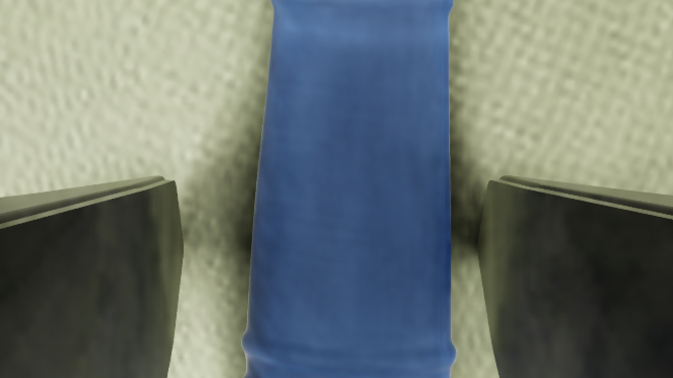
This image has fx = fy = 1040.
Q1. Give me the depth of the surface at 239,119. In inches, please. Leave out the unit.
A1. 4.7

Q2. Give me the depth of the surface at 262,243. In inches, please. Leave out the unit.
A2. 4.5

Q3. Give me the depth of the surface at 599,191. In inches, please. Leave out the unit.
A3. 3.2

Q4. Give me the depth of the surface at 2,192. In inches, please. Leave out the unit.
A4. 4.9

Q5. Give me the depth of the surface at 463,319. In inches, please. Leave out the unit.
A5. 4.9

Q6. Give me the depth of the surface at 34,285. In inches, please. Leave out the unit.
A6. 2.4

